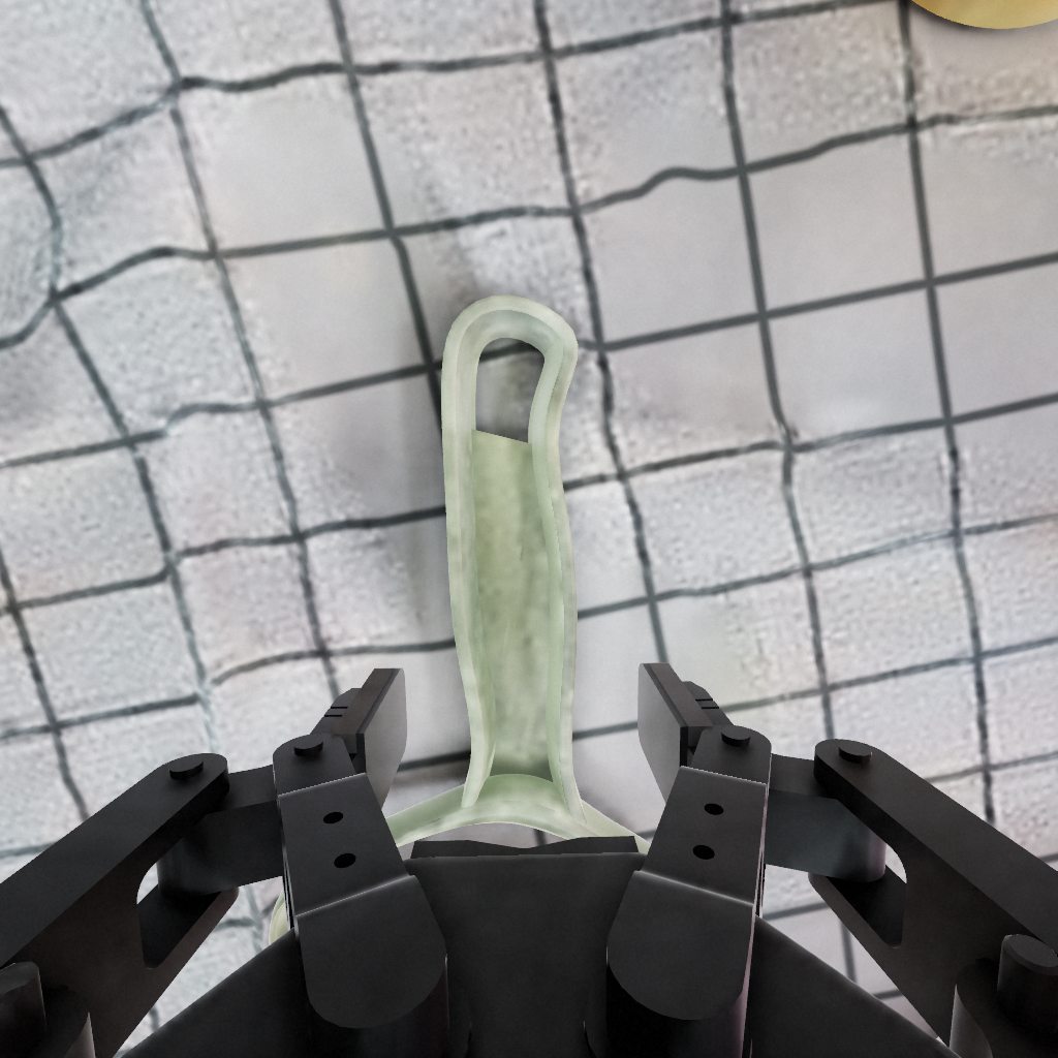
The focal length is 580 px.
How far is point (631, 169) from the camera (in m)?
0.15
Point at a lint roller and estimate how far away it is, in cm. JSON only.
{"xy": [533, 583], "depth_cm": 16.5}
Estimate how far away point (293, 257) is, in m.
0.16
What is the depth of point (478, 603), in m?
0.17
